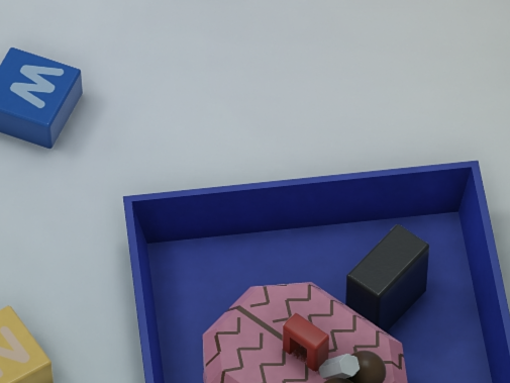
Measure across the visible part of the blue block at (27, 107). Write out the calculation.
Real size: about 3.2 cm
Edge pixels: (17, 138), (44, 57)
Size in pixels = sqrt((44 - 17)^2 + (138 - 57)^2) = 85 px
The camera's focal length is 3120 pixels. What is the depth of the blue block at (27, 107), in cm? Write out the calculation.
Distance = focal length * real size / size in pixels = 3120 * 3.2 / 85 = 117.5 cm
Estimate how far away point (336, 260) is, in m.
1.133
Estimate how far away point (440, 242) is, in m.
1.137
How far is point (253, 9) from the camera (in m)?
1.206
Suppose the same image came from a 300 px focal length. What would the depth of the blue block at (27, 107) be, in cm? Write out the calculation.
Distance = focal length * real size / size in pixels = 300 * 3.2 / 85 = 11.3 cm
